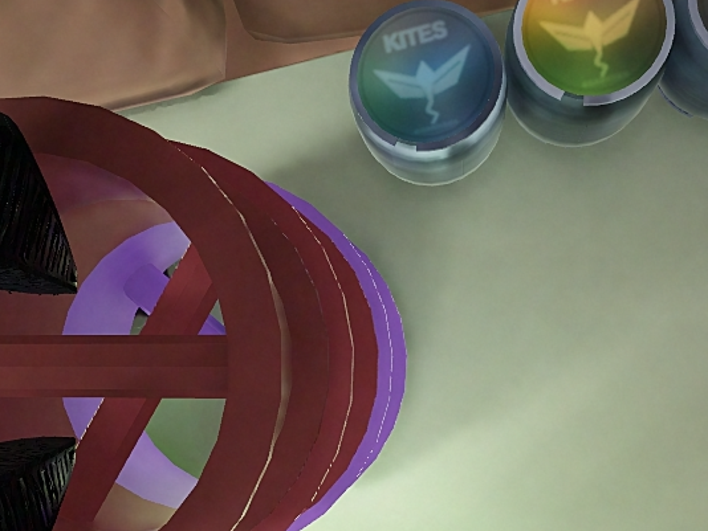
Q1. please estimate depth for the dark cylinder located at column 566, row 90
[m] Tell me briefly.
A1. It's about 0.304 m away.

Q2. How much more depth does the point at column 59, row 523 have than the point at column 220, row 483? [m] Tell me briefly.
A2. My estimate is 0.057 m.

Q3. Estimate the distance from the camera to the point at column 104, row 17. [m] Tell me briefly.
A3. 0.302 m from the camera.

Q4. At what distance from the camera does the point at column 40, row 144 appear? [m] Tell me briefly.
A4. That's 0.189 m.

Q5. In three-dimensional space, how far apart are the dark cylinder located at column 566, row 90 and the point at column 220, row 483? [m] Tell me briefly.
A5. Best guess: 0.195 m.

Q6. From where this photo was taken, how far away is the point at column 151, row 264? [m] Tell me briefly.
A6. Around 0.362 m.

